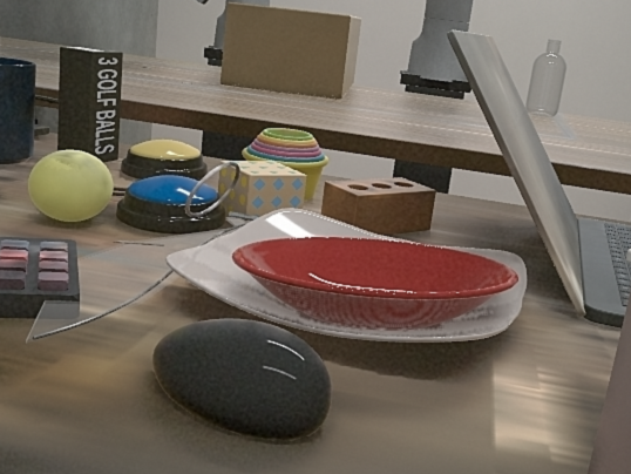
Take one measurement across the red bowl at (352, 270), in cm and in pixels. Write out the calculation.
Real size: about 13.6 cm
Opposite edges: (252, 276), (500, 292)
Size in the image = sqrt((500 - 252)^2 + (292 - 276)^2) = 249 px
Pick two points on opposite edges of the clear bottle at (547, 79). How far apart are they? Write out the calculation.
Real size: about 13.9 cm
Opposite edges: (540, 116), (555, 39)
Size in the image = sqrt((555 - 540)^2 + (116 - 39)^2) = 78 px
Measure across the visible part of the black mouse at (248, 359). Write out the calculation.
Real size: about 5.3 cm
Opposite edges: (225, 429), (261, 321)
Size in the image = sqrt((261 - 225)^2 + (429 - 321)^2) = 114 px
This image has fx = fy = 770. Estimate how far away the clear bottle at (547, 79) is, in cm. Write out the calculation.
Depth = focal length * real size / size in the image = 770 * 13.9 / 78 = 137.2 cm
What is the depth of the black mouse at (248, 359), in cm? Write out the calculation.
Depth = focal length * real size / size in the image = 770 * 5.3 / 114 = 35.8 cm
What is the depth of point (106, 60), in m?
0.813
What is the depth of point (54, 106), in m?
1.003
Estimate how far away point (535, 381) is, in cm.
42.9
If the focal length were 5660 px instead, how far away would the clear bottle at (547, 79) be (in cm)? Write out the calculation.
Depth = focal length * real size / size in the image = 5660 * 13.9 / 78 = 1008.6 cm
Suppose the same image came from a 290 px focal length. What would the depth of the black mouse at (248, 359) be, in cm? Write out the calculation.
Depth = focal length * real size / size in the image = 290 * 5.3 / 114 = 13.5 cm
